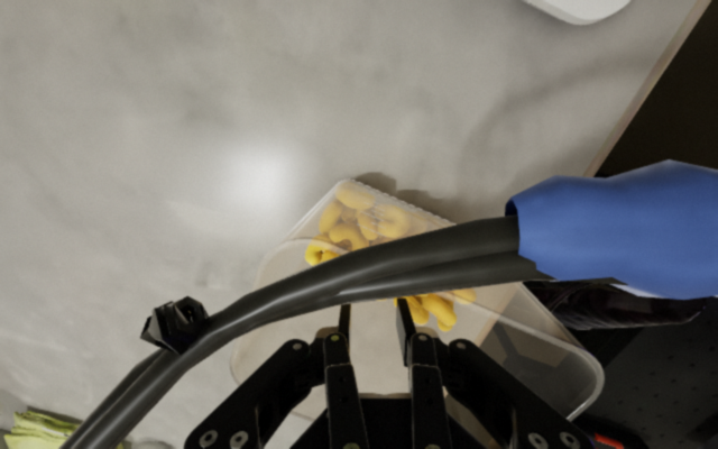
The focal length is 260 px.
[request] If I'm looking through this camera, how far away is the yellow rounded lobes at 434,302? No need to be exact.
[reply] 22 cm
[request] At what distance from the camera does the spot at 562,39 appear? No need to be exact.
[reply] 19 cm
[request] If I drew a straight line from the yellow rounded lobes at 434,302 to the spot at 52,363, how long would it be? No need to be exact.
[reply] 56 cm
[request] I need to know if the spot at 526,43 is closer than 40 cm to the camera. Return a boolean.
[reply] True
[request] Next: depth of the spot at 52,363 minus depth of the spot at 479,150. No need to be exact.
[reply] 16 cm
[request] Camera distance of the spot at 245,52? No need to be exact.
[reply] 21 cm
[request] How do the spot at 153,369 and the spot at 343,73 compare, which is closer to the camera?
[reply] The spot at 153,369
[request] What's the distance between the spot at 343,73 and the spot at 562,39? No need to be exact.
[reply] 16 cm
